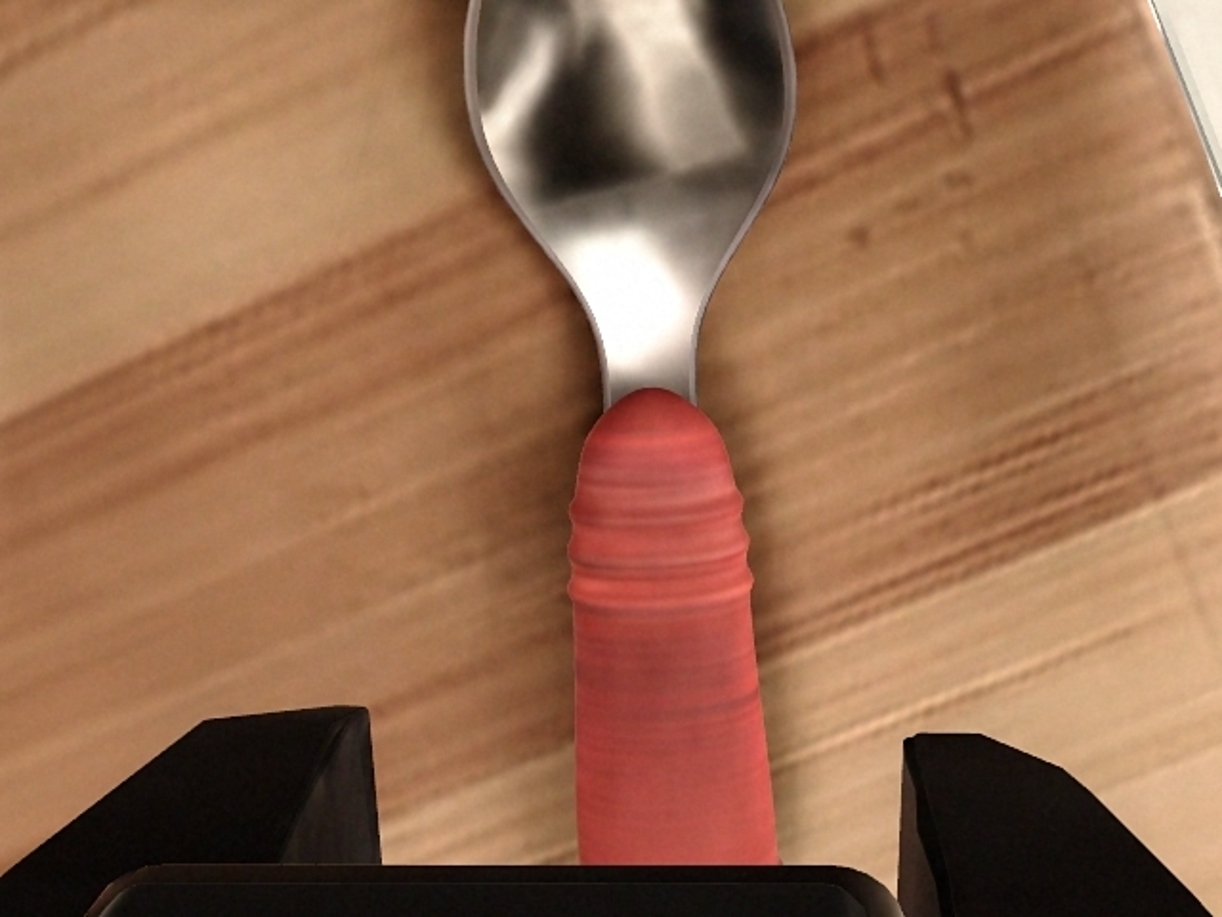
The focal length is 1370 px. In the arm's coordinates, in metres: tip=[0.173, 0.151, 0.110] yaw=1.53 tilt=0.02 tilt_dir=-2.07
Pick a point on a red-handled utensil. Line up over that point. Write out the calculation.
Red-handled utensil: pixel (671, 746)
Spot straight below the gripper: (656, 719)
Gap right in the picture ≈ 0.001 m
Gap up in the picture ≈ -0.002 m
Picture right, in the arm's axes = (cos(yaw), sin(yaw)) = (cos(1.53), sin(1.53)) = (0.041, 0.999)
Picture up, in the arm's axes = (-sin(yaw), cos(yaw)) = (-0.999, 0.041)
Move = gap right · picture right + gap up · picture up = 0.001 · (0.041, 0.999) + (-0.002) · (-0.999, 0.041) = (0.002, 0.001) m
Goal = tip + move = (0.173, 0.151) + (0.002, 0.001) = (0.175, 0.152) m
Distance to move = √(0.002² + 0.001²) = 0.002 m
Lined up before moving (within 0.02 m)? 0.002 < 0.02, so yes
